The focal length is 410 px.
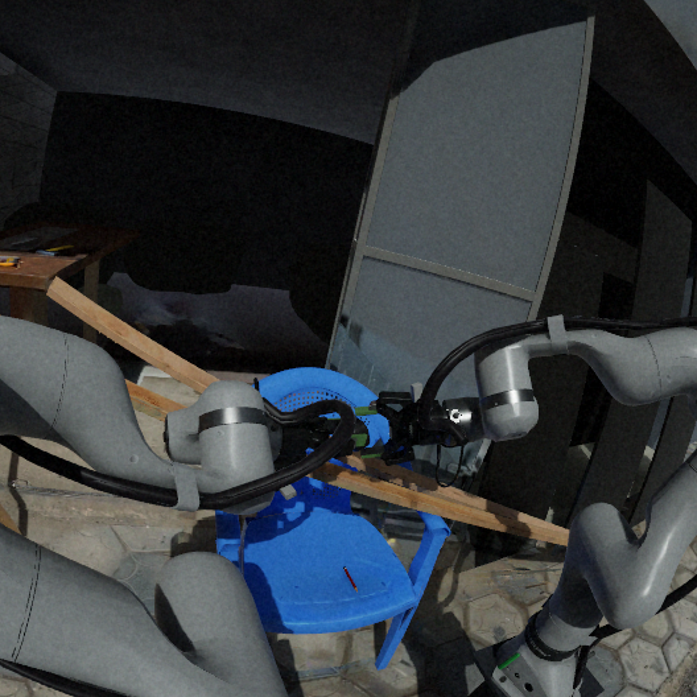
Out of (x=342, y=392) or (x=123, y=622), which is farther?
(x=342, y=392)

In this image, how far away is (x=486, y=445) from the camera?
4.174 ft

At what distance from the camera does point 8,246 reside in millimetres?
1318

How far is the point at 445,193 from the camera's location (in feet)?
3.597

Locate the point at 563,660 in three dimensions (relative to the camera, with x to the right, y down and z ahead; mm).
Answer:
(396, 581, 522)

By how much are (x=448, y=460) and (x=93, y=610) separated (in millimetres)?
1252

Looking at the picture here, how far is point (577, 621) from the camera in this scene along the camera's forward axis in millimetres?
506

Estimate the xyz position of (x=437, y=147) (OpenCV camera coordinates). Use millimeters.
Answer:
(261, -584, 1062)

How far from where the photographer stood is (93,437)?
323 mm

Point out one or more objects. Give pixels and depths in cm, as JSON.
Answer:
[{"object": "narrow wooden plank", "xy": [516, 527], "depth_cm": 105.3}]

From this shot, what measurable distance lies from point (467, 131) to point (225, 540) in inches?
47.97

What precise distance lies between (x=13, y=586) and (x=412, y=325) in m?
1.159

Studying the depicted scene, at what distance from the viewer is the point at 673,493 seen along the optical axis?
455 mm

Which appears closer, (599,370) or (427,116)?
(599,370)

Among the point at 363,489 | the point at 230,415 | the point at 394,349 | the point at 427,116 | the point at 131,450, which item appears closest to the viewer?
the point at 131,450

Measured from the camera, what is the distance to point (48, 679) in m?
0.152

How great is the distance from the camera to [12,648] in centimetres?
14.5

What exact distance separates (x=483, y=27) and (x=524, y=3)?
7.04 inches
